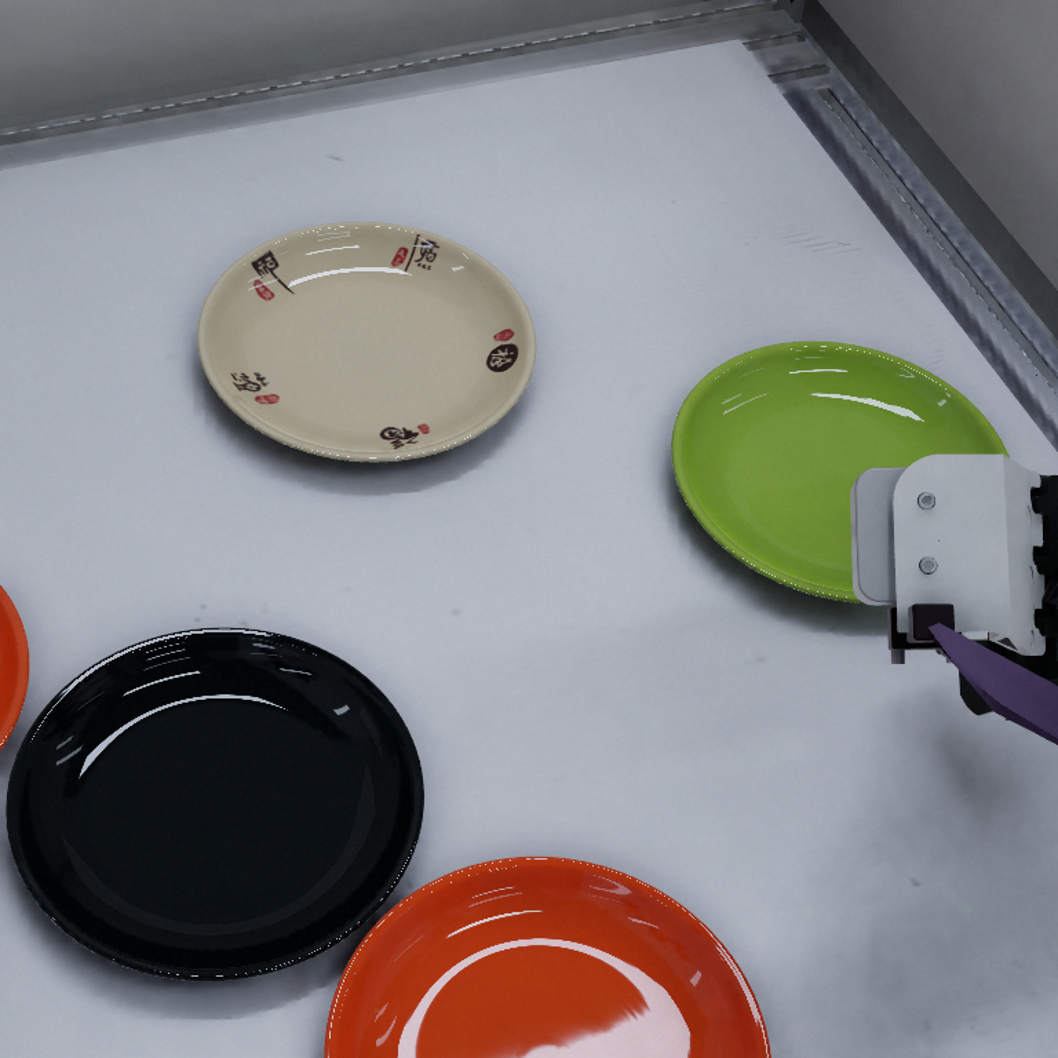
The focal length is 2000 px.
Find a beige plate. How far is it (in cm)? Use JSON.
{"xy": [413, 335], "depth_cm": 90.7}
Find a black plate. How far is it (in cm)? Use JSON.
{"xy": [270, 854], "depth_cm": 72.7}
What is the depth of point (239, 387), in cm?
86.9
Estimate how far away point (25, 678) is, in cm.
75.2
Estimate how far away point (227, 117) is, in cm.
102.1
